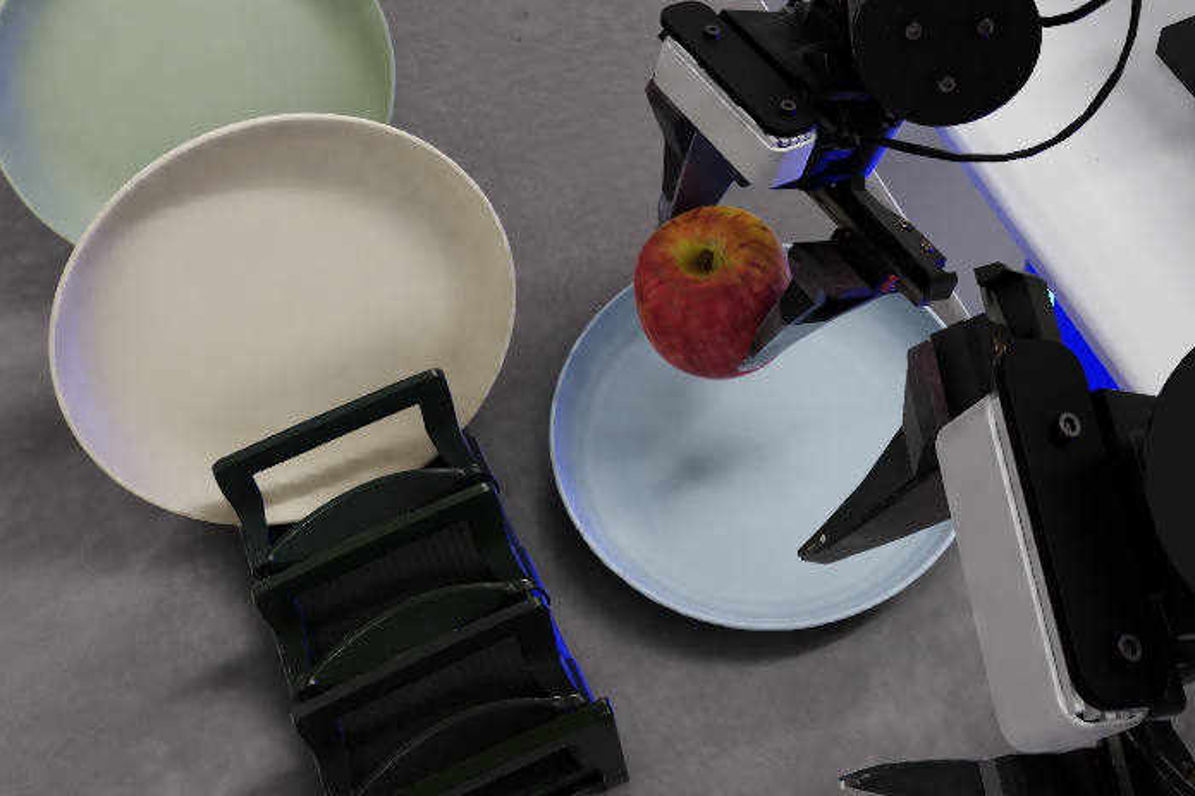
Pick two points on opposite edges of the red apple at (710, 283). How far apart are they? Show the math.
Real size ≈ 7.3 cm
Opposite edges: (696, 376), (723, 206)
Apparent size = √((723 − 696)² + (376 − 206)²) = 172 px
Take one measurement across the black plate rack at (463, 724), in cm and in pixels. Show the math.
Real size ≈ 11.2 cm
Opposite edges: (287, 677), (538, 570)
Apparent size = √((538 − 287)² + (677 − 570)²) = 273 px
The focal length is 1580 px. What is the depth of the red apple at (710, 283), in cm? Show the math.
Distance = focal length × real size / apparent size = 1580 × 7.3 / 172 = 67.1 cm
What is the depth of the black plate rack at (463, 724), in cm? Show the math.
Distance = focal length × real size / apparent size = 1580 × 11.2 / 273 = 64.8 cm
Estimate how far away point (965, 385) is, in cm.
39.9
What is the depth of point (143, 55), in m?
0.77
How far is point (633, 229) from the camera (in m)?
0.81
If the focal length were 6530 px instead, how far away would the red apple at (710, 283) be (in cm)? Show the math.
Distance = focal length × real size / apparent size = 6530 × 7.3 / 172 = 277.1 cm
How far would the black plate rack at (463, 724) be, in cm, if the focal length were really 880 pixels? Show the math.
Distance = focal length × real size / apparent size = 880 × 11.2 / 273 = 36.1 cm
